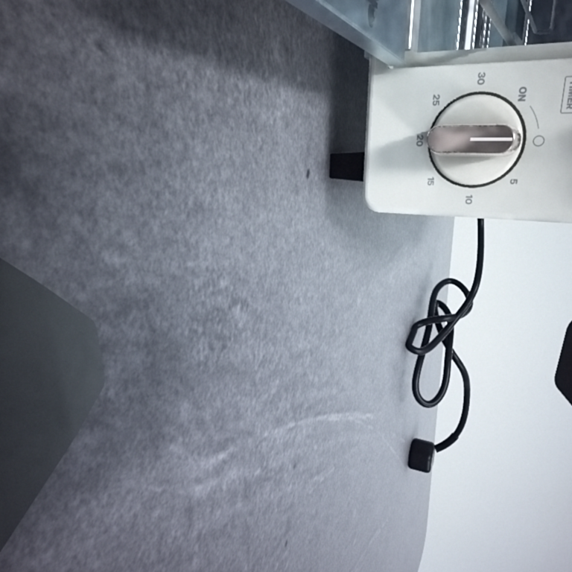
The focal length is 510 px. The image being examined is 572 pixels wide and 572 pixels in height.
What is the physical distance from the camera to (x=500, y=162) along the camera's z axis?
0.211 metres

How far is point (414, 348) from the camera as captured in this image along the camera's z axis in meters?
0.507

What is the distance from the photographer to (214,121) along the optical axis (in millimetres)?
170

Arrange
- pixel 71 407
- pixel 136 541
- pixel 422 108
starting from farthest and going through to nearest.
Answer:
pixel 422 108 > pixel 136 541 > pixel 71 407

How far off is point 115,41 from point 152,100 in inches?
0.71

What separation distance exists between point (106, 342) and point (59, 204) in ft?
0.128

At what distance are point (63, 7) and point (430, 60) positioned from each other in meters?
0.168

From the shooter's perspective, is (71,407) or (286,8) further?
(286,8)

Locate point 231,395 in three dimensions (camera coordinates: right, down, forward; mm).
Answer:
(-22, 44, 203)

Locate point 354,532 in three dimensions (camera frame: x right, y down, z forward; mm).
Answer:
(56, 202, 417)

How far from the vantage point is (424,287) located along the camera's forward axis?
22.89 inches

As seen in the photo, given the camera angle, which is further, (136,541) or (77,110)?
(136,541)

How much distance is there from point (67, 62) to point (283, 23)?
0.116m

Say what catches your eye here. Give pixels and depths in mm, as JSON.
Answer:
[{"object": "black power cord", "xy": [421, 450], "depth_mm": 612}]

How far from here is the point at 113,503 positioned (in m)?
0.147

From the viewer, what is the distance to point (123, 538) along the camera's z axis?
153 millimetres

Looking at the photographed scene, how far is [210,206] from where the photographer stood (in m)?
0.174

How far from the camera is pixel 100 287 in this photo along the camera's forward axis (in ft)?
0.435
